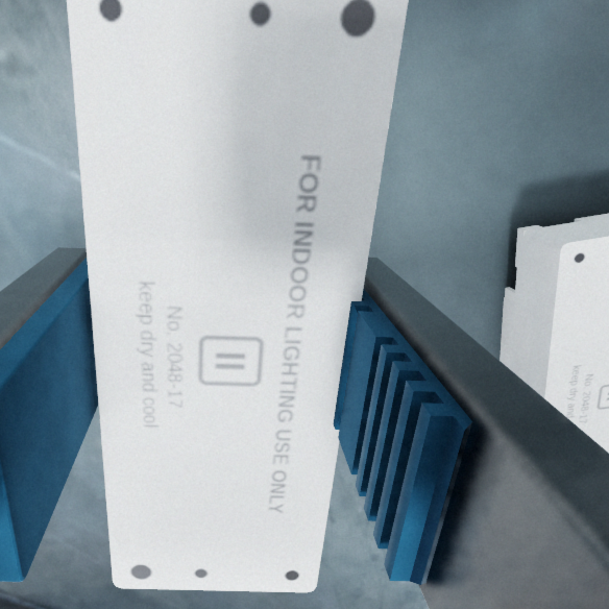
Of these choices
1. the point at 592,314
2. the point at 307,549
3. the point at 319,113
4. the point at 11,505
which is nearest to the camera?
the point at 11,505

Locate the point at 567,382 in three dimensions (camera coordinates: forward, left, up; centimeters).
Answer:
(15.1, -6.9, -2.2)

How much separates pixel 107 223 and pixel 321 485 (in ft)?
0.173

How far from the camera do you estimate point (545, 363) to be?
0.149m

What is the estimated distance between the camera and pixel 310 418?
75mm

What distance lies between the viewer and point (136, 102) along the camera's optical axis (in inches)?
2.18

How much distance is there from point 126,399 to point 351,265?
38mm

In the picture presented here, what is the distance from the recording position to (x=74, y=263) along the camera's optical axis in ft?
0.227

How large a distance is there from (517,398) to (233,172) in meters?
0.039

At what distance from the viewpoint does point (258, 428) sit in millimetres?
74

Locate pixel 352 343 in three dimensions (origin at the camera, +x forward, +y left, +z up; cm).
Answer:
(6.7, -0.5, -0.5)

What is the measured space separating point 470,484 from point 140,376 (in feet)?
0.148

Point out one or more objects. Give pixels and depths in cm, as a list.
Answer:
- white component (192,124): 5.8 cm

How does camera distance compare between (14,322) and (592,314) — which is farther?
(592,314)

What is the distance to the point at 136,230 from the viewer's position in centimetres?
6.0

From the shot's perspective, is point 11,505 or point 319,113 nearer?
point 11,505

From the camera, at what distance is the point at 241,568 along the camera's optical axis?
0.084 m

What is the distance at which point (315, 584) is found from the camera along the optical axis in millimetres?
88
